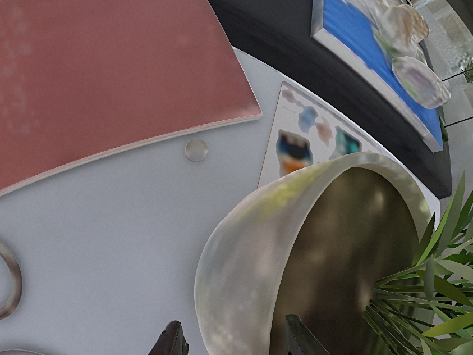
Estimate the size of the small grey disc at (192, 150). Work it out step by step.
Physical size ≈ 2.3 cm
Edges: (184, 150), (208, 150)
Size in pixels = 208 − 184 = 24 px
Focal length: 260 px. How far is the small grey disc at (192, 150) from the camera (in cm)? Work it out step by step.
Distance = focal length × physical size ÷ size in pixels = 260 × 2.3 ÷ 24 = 24.9 cm
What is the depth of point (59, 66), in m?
0.177
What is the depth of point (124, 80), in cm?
20.2
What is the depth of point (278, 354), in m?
0.108
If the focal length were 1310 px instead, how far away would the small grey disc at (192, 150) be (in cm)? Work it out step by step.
Distance = focal length × physical size ÷ size in pixels = 1310 × 2.3 ÷ 24 = 125.5 cm
